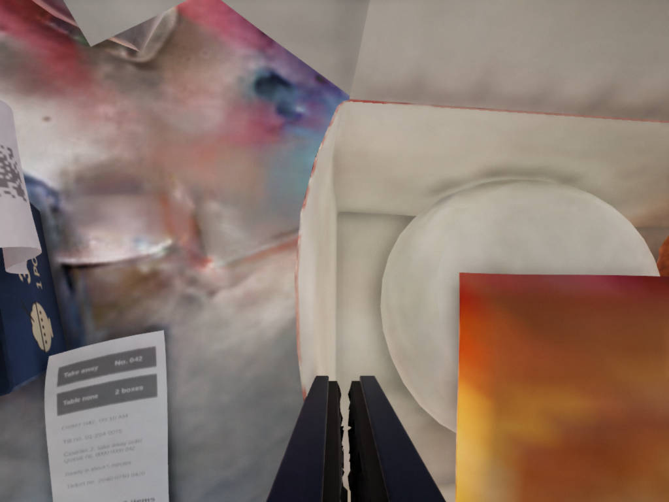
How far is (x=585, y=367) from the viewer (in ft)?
0.327

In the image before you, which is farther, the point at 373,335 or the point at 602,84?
the point at 373,335

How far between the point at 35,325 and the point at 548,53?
0.777 ft

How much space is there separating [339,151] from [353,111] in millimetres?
19

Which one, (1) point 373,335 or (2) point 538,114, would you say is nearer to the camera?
(2) point 538,114

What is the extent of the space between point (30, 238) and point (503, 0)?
156mm

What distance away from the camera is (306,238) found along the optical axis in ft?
0.287

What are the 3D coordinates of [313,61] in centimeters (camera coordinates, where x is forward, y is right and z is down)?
(8.3, -0.4, -4.1)

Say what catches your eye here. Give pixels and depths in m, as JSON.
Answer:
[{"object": "white receipt", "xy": [90, 434], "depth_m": 0.208}]

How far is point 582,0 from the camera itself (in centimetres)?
7.1

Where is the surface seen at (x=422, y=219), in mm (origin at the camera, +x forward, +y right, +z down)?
(131, 30, -11)

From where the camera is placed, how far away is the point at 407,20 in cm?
7.3

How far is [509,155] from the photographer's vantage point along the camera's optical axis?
0.116 meters

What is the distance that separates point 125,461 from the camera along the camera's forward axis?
212 mm

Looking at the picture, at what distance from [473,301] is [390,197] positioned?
0.056m

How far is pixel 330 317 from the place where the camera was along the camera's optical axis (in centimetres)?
13.0

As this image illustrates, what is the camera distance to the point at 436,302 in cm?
11.0
